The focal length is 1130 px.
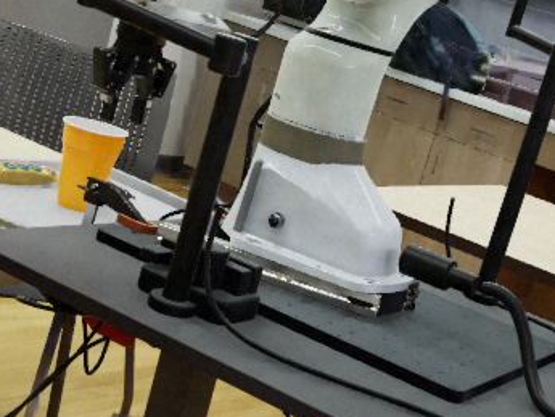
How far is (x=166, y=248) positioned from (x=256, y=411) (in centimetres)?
191.6

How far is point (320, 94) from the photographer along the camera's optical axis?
1.192m

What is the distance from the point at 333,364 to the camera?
1.044 m

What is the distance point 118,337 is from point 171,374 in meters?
0.114

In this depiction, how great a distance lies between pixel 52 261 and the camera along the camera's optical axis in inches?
44.49

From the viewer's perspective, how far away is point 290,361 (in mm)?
1002

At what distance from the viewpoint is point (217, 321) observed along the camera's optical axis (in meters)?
1.065

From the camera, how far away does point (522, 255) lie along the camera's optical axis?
2226 millimetres

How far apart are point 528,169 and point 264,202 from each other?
0.382 metres

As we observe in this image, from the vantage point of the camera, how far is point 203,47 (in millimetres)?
951

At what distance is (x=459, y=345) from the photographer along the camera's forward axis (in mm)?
1169

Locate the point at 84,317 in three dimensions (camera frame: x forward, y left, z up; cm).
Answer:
(130.9, 21.9, -12.5)

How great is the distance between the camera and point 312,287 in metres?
1.192

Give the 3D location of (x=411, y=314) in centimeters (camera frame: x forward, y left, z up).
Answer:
(123.7, -14.7, -11.7)

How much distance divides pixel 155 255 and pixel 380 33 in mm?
344

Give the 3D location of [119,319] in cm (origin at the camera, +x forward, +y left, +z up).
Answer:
(103.4, 14.2, -10.0)

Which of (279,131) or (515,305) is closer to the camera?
(515,305)

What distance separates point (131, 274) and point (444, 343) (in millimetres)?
329

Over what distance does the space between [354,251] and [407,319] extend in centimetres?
10.4
